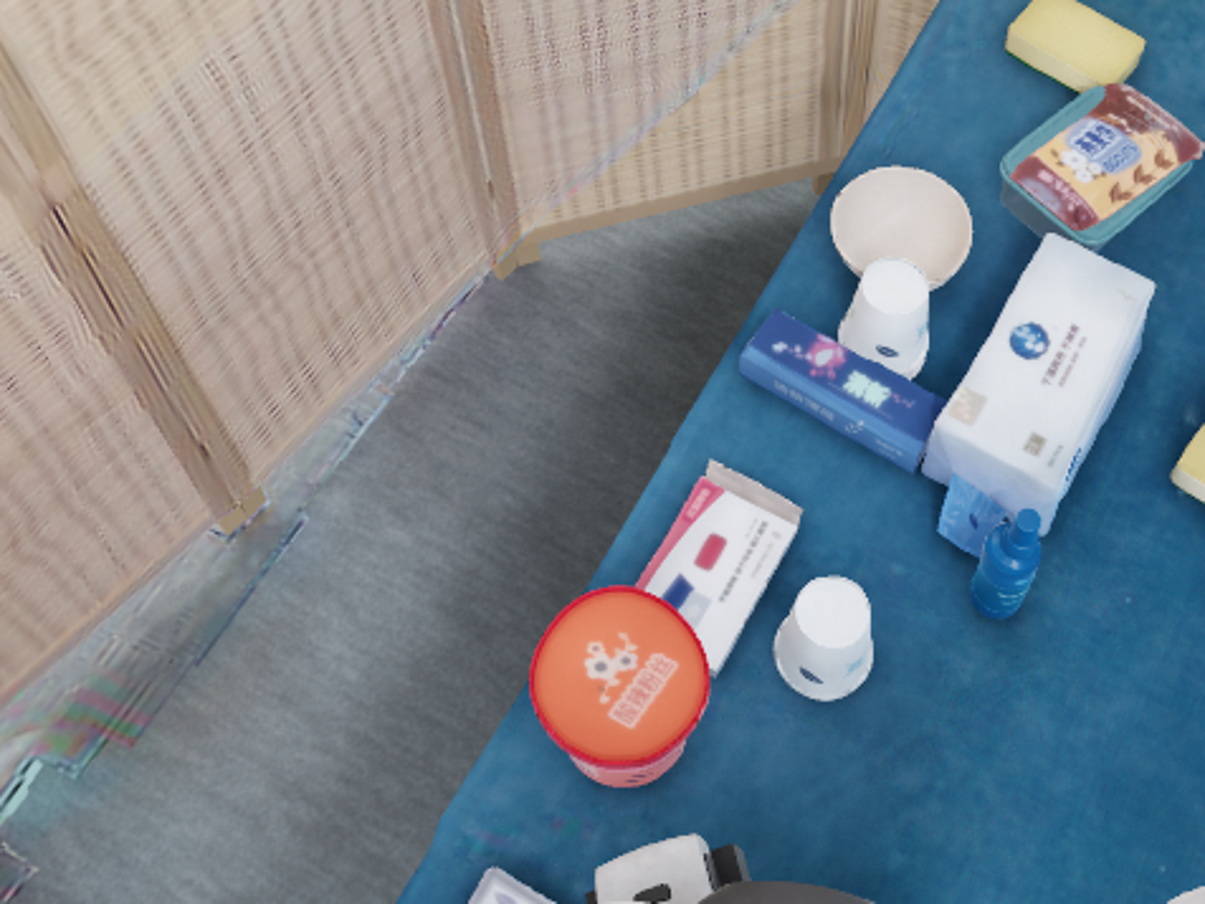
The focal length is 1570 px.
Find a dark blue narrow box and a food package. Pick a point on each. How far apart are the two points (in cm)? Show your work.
Dark blue narrow box: pixel (831, 398), depth ~ 123.7 cm
Food package: pixel (1148, 145), depth ~ 131.0 cm
Difference in the image plane ~ 34.1 cm
Depth difference = 131.0 - 123.7 = 7.3 cm
Straight-line distance = sqrt(difference in the image plane**2 + depth difference**2) = sqrt(34.1**2 + 7.3**2) = 34.9 cm
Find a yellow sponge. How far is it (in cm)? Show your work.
Position in the image: (1061, 36)
Edge pixels: (1019, 15), (1128, 75)
Span in the image = sqrt((1128 - 1019)**2 + (75 - 15)**2) = 124 px
Real span ~ 11.5 cm
Depth = focal length * real span / span in the image = 1570 * 11.5 / 124 = 145.6 cm
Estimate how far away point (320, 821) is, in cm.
183.7
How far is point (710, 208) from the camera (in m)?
2.292
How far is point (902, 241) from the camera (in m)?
1.352
